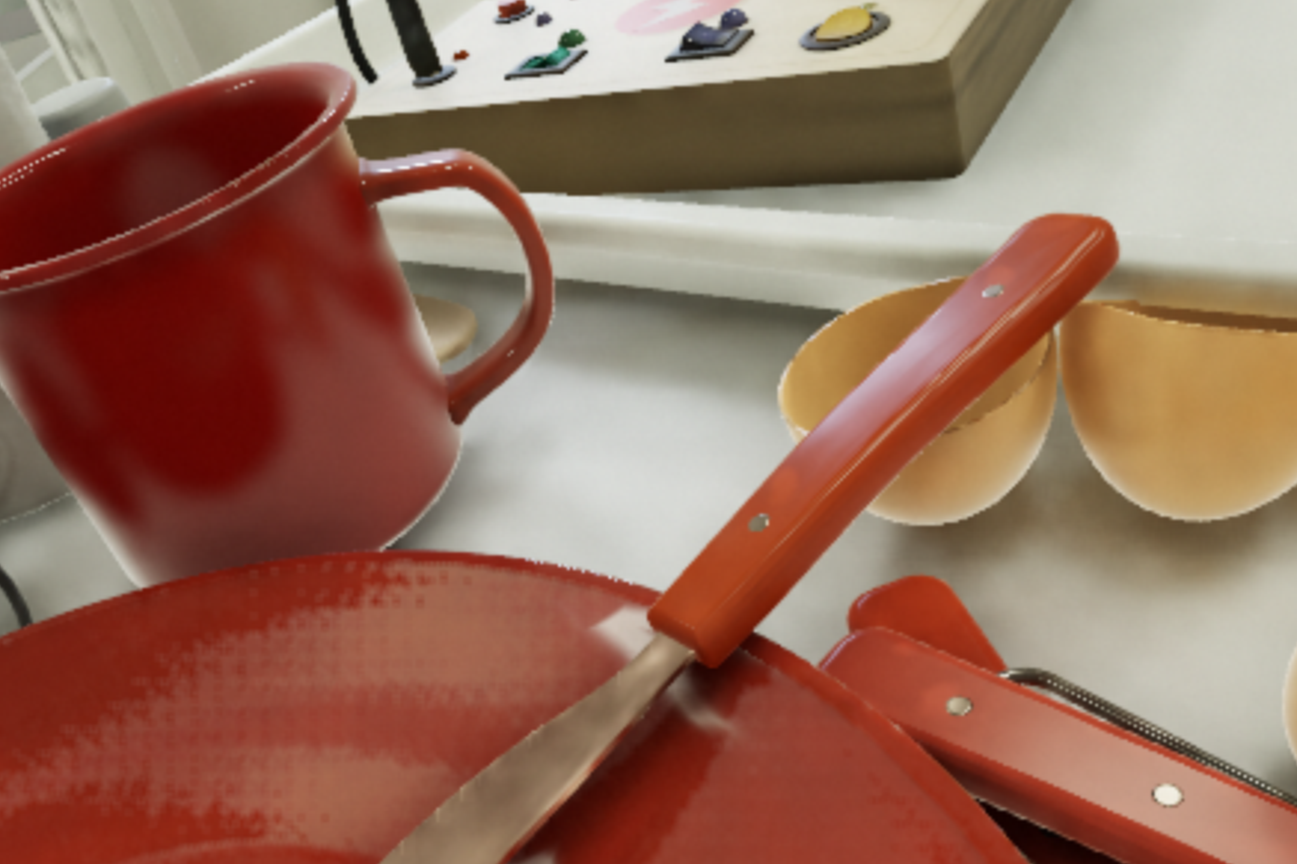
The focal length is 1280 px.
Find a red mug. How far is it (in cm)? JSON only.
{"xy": [84, 274], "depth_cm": 21.2}
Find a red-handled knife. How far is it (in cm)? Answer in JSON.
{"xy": [823, 482], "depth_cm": 17.8}
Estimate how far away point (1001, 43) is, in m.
0.326
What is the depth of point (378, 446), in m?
0.251
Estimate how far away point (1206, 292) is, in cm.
20.6
